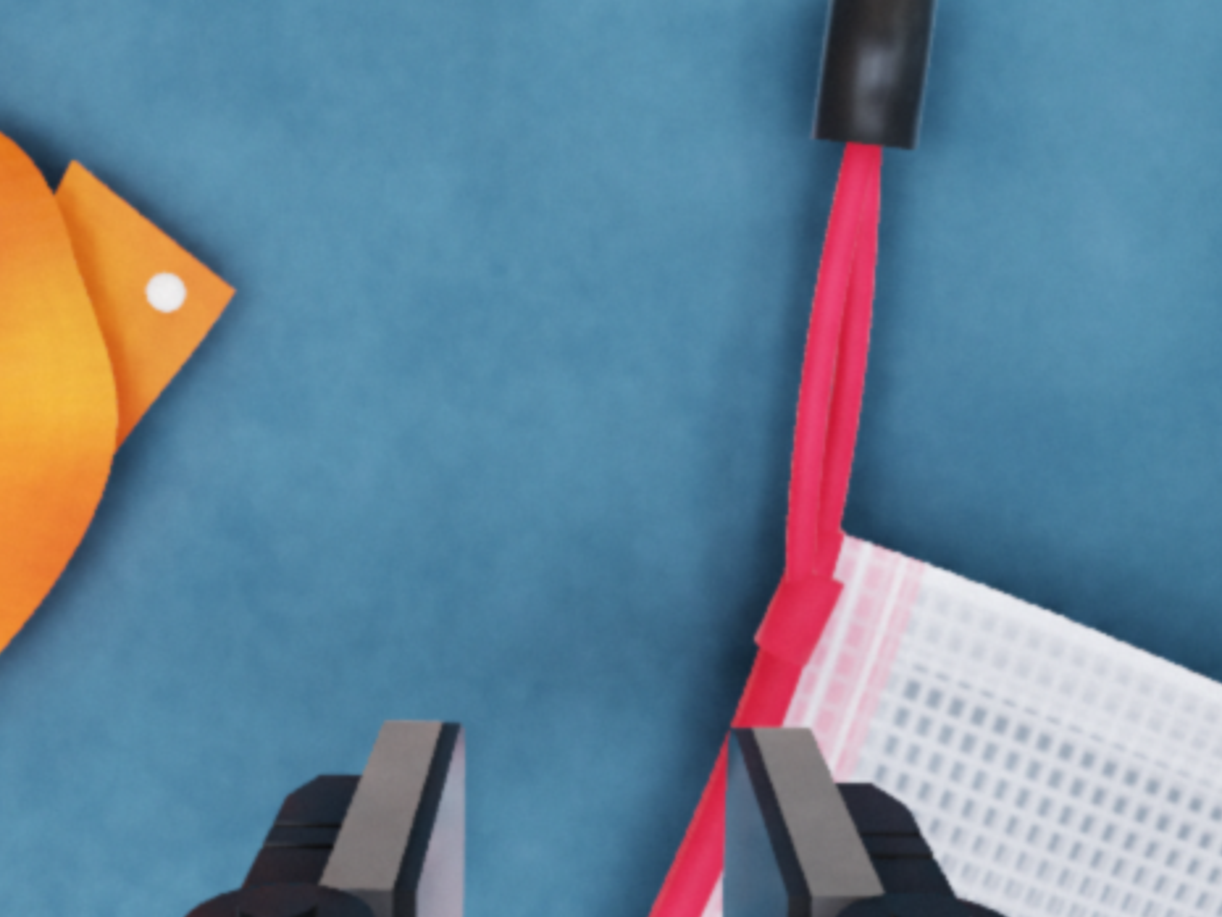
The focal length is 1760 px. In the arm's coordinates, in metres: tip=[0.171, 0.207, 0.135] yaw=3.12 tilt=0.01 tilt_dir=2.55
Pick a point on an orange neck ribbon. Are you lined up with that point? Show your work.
Orange neck ribbon: pixel (93, 274)
Spot straight below the gripper: (588, 651)
Offset right in the picture ≈ -0.056 m
Offset up in the picture ≈ 0.044 m
Picture right, in the arm's axes = (cos(yaw), sin(yaw)) = (cos(3.12), sin(3.12)) = (-1.000, 0.022)
Picture up, in the arm's axes = (-sin(yaw), cos(yaw)) = (-0.022, -1.000)
Move = offset right · picture right + offset up · picture up = -0.056 · (-1.000, 0.022) + 0.044 · (-0.022, -1.000) = (0.055, -0.045) m
Goal = tip + move = (0.171, 0.207) + (0.055, -0.045) = (0.226, 0.162) m
Distance to move = √(0.055² + (-0.045)²) = 0.071 m
Lined up (within 0.02 m)? 0.071 ≥ 0.02, so no
